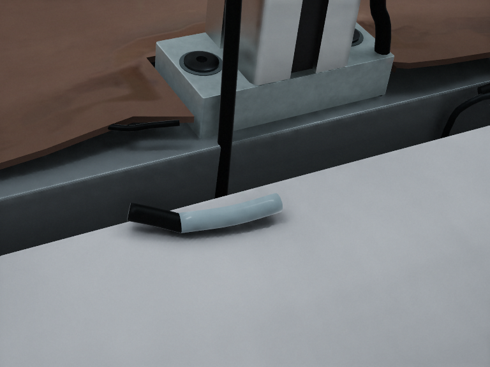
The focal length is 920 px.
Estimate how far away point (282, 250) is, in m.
0.282
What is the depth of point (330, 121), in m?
0.333
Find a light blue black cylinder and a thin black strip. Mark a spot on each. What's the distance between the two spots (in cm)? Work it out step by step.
Light blue black cylinder: pixel (180, 225), depth ≈ 27.8 cm
Thin black strip: pixel (126, 129), depth ≈ 30.0 cm
Difference across the image ≈ 3.6 cm
Depth difference = 30.0 - 27.8 = 2.2 cm
Straight-line distance = √(difference across the image² + depth difference²) = √(3.6² + 2.2²) = 4.2 cm
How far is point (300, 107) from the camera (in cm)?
33.0
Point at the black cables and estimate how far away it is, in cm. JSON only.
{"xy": [485, 92], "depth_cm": 35.2}
